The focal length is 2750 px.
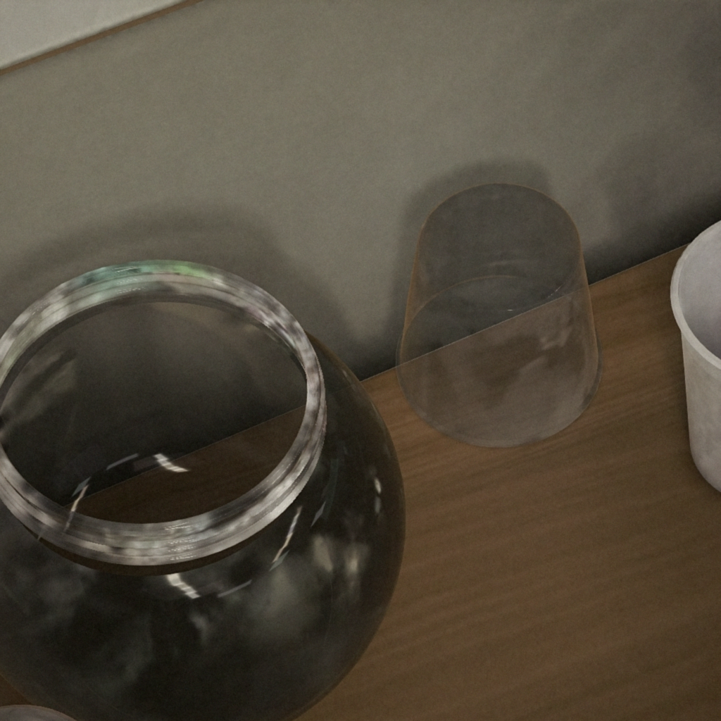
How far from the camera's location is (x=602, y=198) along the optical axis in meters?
1.212

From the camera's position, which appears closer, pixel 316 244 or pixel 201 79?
pixel 201 79

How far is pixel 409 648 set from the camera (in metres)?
1.101

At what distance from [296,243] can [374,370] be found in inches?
4.85

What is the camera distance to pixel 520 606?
1109mm

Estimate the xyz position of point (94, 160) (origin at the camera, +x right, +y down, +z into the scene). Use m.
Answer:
(-0.100, -0.075, 1.036)

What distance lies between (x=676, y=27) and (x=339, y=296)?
18.4 cm

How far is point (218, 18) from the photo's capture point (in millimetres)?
1002

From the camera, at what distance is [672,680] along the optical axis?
108.9 centimetres

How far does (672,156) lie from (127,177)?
0.904ft

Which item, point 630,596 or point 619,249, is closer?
point 630,596

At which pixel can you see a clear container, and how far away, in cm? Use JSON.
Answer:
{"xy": [504, 258], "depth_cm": 109.7}

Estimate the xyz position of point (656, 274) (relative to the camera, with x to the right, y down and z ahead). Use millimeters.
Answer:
(128, -37, 1192)

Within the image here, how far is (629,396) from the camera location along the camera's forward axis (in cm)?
116.0

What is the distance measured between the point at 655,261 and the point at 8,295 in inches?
11.45

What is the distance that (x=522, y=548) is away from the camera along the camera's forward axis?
1.124m

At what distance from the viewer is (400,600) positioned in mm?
1113

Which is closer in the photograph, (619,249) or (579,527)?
(579,527)
